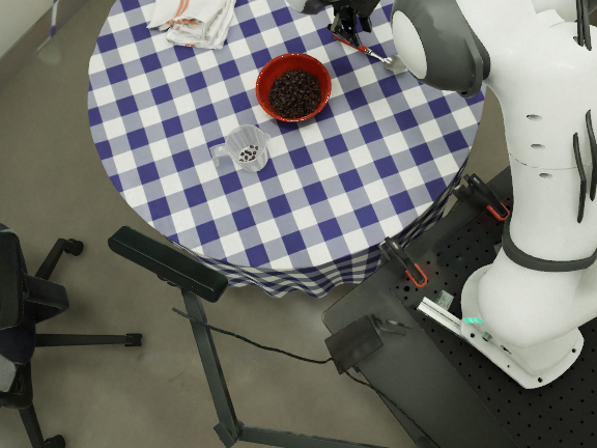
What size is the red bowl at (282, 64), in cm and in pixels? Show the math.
True size ≈ 16.5 cm
Edges: (255, 87), (331, 87)
Apparent size = 331 − 255 = 76 px
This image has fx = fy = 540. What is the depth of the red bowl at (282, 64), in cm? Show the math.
Distance from the camera = focal length × true size ÷ apparent size = 540 × 16.5 ÷ 76 = 117.2 cm
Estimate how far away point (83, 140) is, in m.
2.02
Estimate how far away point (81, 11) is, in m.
2.16
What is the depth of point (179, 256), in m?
0.73
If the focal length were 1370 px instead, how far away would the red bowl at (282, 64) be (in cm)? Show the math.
Distance from the camera = focal length × true size ÷ apparent size = 1370 × 16.5 ÷ 76 = 297.4 cm
